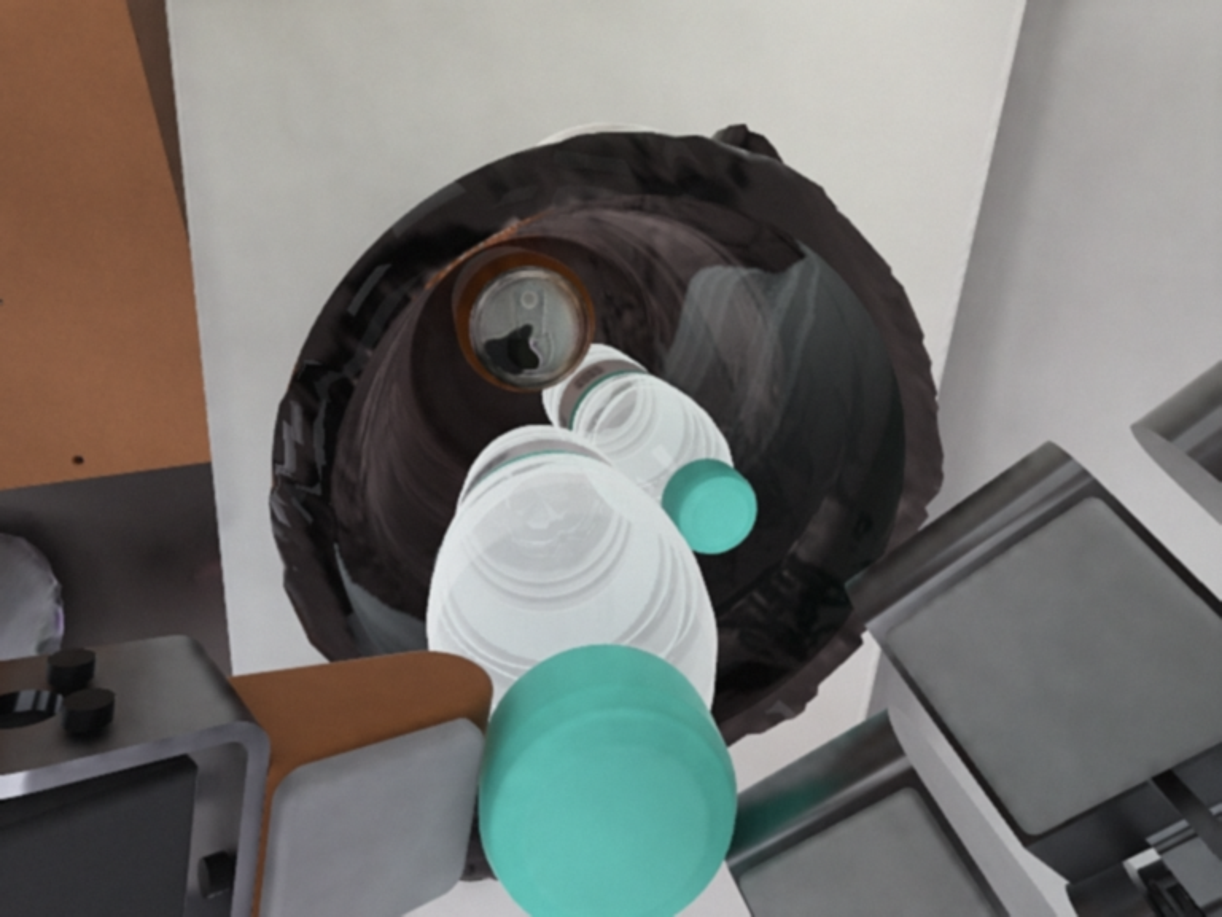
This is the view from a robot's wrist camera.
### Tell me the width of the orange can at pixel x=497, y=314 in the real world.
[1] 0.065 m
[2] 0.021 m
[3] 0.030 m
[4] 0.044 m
[1]

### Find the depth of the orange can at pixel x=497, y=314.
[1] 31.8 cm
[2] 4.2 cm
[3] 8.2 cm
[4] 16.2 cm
[1]

